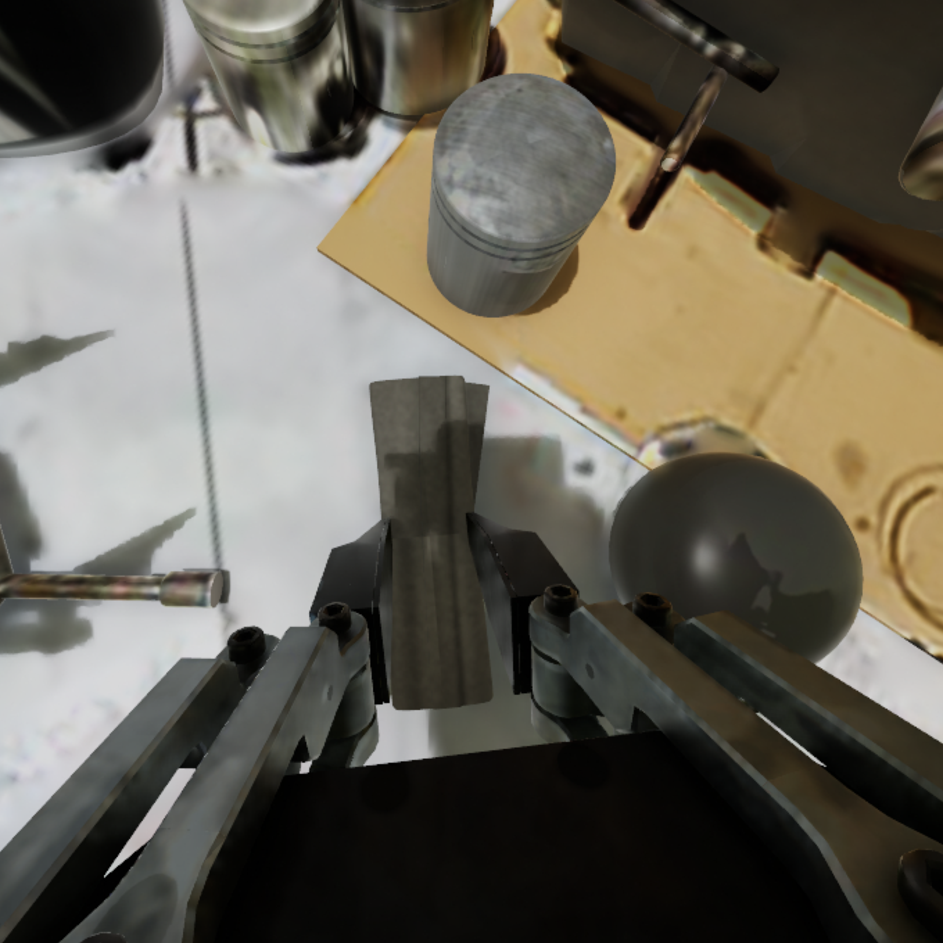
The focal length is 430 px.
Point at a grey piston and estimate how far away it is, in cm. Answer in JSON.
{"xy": [559, 150], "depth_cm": 12.3}
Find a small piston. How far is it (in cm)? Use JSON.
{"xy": [282, 83], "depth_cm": 15.6}
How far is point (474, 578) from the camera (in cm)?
13.3
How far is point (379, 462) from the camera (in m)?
0.137
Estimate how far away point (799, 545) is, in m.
0.133
